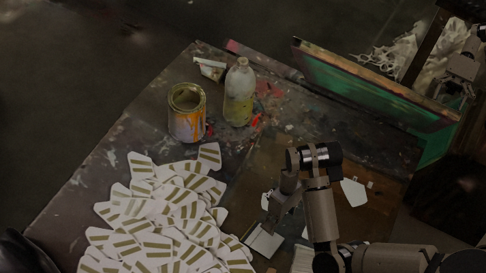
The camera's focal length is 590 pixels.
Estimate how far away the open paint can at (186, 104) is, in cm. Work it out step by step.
True size ≈ 17.3 cm
Endpoints: (186, 82), (186, 142)
Size in the image = 142 − 82 = 60 px
Depth = focal length × true size / size in the image = 590 × 17.3 / 60 = 170.1 cm
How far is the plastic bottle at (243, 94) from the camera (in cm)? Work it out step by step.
True size ≈ 8.4 cm
Endpoints: (225, 93), (254, 96)
Size in the image = √((254 − 225)² + (96 − 93)²) = 29 px
Depth = focal length × true size / size in the image = 590 × 8.4 / 29 = 170.9 cm
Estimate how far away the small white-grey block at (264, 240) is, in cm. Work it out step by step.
True size ≈ 9.6 cm
Endpoints: (247, 230), (277, 249)
Size in the image = √((277 − 247)² + (249 − 230)²) = 36 px
Depth = focal length × true size / size in the image = 590 × 9.6 / 36 = 157.3 cm
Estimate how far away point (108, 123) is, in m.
2.788
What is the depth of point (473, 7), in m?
2.304
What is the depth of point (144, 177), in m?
1.647
